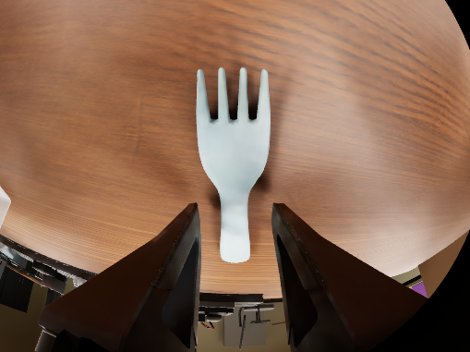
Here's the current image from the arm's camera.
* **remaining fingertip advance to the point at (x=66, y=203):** 1.3 centimeters
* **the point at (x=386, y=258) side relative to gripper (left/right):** right
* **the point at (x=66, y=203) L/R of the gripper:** left
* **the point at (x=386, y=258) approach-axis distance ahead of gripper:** 6.1 centimeters
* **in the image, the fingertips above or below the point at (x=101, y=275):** above
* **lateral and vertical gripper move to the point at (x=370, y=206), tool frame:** 8.6 centimeters right / 1.7 centimeters down
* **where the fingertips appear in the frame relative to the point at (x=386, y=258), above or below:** above
